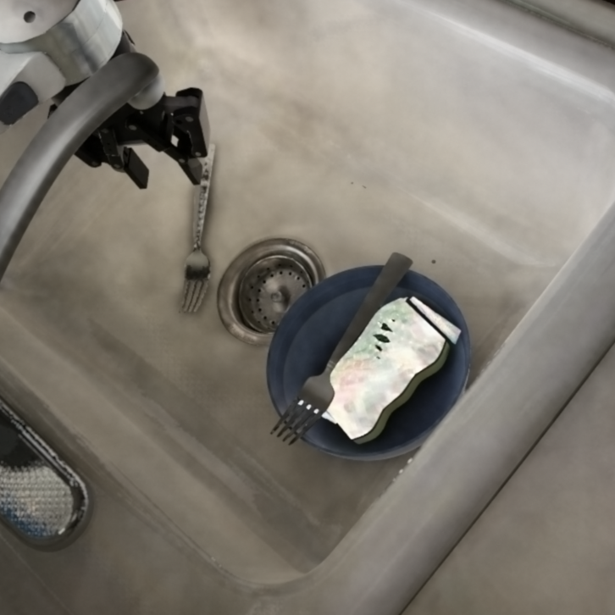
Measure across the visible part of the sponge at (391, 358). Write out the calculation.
Actual size: about 11.5 cm
Opposite edges: (333, 421), (426, 321)
Size in the image = sqrt((426 - 333)^2 + (421 - 321)^2) = 137 px
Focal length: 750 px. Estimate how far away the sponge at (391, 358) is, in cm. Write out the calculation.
Depth = focal length * actual size / size in the image = 750 * 11.5 / 137 = 63.0 cm
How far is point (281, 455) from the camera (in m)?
0.67
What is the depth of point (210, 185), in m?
0.79
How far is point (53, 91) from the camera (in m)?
0.52
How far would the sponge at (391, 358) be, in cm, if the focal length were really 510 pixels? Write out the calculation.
Depth = focal length * actual size / size in the image = 510 * 11.5 / 137 = 42.8 cm
